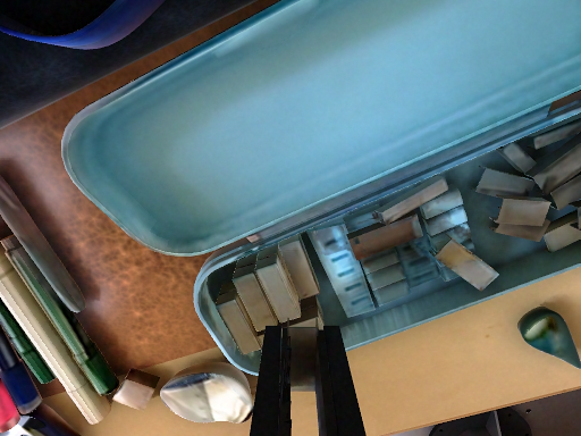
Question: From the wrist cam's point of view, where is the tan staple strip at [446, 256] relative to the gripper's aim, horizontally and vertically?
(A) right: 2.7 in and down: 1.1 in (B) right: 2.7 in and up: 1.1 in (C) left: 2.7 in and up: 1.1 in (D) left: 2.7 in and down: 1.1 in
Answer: B

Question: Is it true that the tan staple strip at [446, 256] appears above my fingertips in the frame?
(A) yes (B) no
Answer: A

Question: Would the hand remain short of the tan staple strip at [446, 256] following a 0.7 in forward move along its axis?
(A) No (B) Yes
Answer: B

